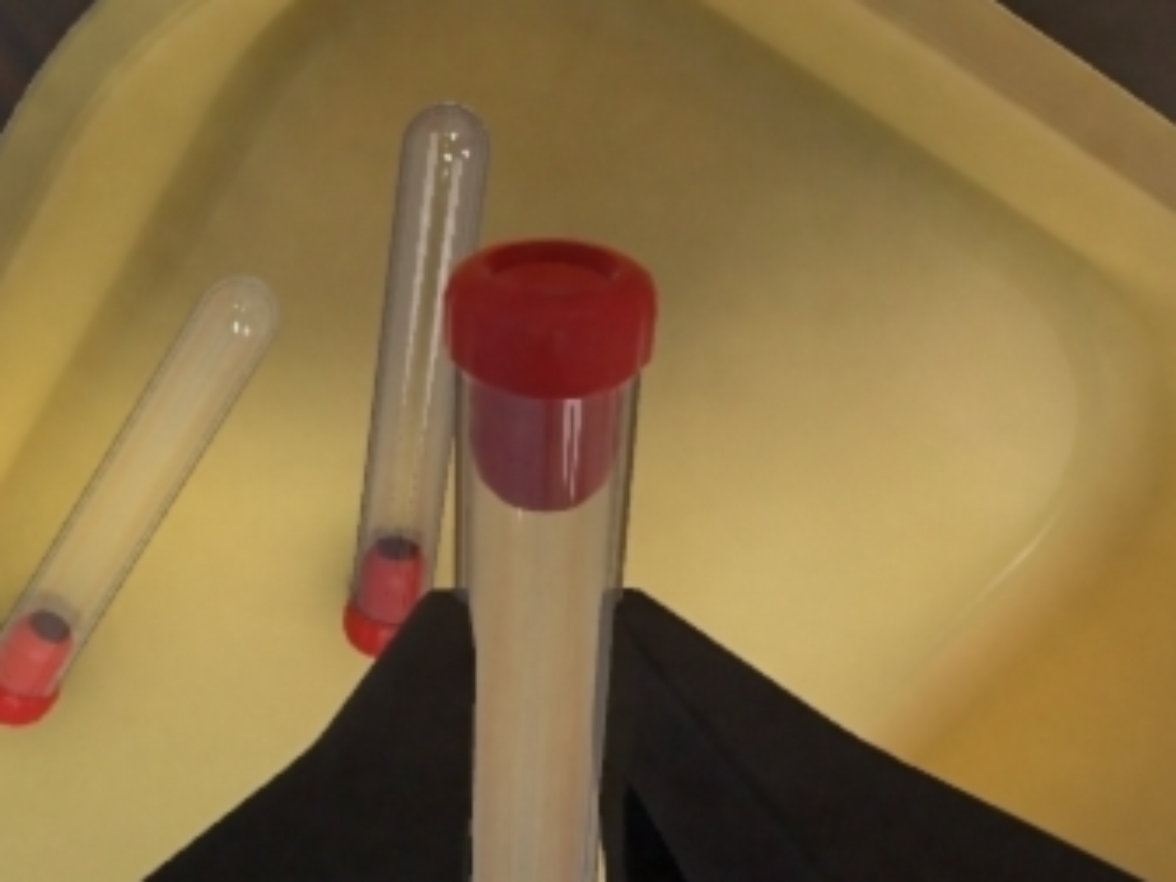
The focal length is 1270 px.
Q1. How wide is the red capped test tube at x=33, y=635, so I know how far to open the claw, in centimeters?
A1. 1.1cm

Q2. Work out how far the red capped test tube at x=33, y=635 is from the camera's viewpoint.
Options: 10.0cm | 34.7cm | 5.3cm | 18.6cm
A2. 18.6cm

